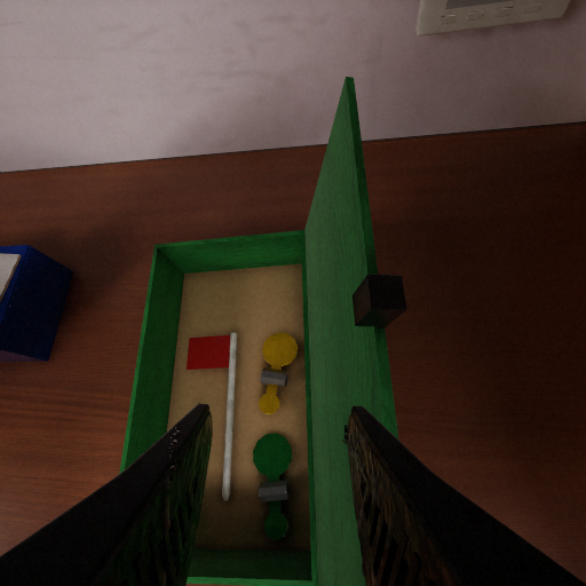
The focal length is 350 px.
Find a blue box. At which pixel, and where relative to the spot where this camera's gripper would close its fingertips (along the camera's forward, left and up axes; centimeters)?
(42, 290), offset (38.5, 34.5, 4.0)

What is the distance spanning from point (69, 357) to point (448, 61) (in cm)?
63.5

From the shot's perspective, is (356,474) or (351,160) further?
(351,160)

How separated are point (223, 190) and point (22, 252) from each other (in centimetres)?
28.8

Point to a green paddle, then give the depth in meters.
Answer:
[271,462], 0.384 meters

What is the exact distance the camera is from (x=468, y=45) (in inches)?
16.23

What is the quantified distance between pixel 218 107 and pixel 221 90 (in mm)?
28

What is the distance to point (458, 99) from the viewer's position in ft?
1.568

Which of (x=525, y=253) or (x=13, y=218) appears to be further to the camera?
(x=13, y=218)

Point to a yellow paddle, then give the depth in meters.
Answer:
(282, 343), 0.436 meters

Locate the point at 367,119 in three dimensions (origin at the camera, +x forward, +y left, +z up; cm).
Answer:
(51.4, -11.2, 25.8)

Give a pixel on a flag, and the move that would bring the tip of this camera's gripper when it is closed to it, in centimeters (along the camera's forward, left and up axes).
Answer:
[222, 350], offset (34.9, 8.7, -3.8)

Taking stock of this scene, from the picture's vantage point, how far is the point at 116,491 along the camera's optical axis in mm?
54

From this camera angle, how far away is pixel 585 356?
389 mm

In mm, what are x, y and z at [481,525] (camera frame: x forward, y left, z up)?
(49, -27, -33)

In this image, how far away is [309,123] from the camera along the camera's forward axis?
524mm

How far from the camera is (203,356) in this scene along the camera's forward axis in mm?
448

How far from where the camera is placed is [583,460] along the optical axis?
35.4cm

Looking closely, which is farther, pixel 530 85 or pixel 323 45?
pixel 530 85

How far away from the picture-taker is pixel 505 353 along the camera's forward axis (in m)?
0.403

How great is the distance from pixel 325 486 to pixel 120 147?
59.6 cm
